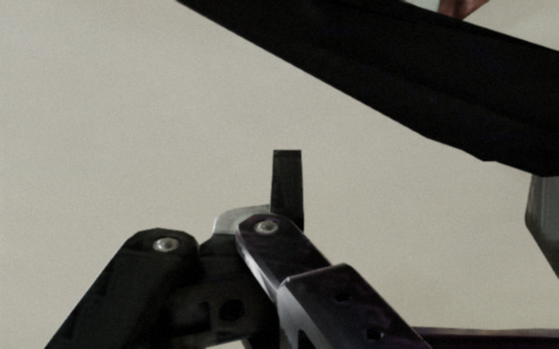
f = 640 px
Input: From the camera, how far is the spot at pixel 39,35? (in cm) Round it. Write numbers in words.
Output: thirty-one centimetres
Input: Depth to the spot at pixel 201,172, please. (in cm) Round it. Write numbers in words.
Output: forty-one centimetres
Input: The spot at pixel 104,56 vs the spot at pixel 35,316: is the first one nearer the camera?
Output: yes
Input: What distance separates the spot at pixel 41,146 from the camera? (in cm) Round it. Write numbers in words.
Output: thirty-nine centimetres
